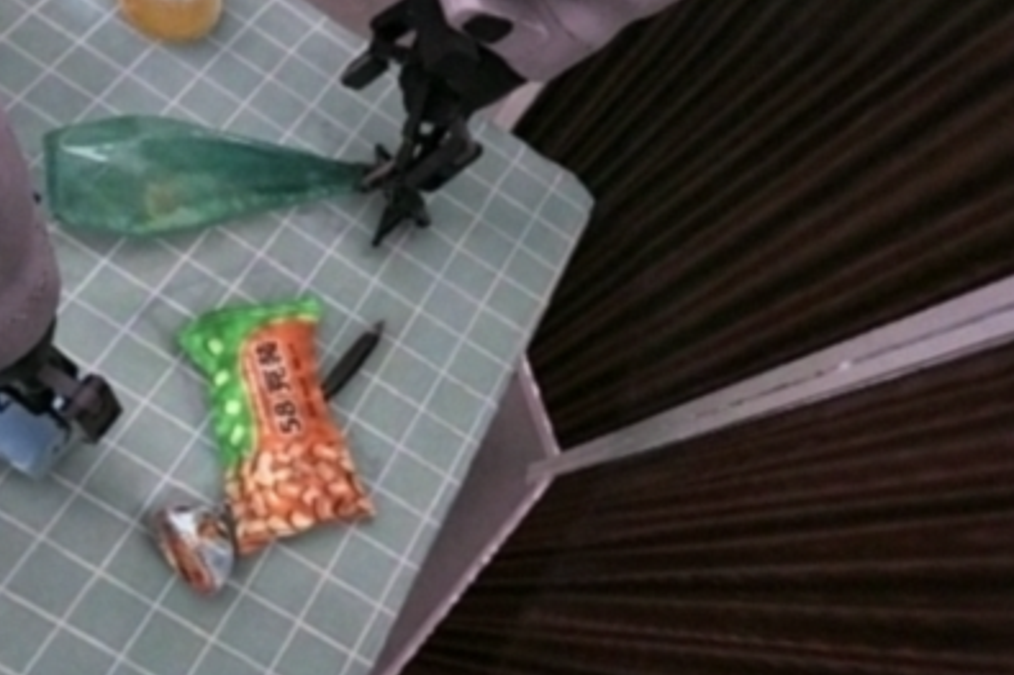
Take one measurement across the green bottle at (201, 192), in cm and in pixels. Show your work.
Real size ≈ 8.2 cm
Endpoints: (201, 126), (201, 230)
Apparent size = 230 - 126 = 104 px
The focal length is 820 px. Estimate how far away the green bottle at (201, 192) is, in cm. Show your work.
Depth = focal length · real size / apparent size = 820 · 8.2 / 104 = 64.7 cm
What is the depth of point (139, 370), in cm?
64.4
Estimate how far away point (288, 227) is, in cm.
72.7
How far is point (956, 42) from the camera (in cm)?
66.1
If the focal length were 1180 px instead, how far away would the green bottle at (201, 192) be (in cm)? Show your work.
Depth = focal length · real size / apparent size = 1180 · 8.2 / 104 = 93.0 cm
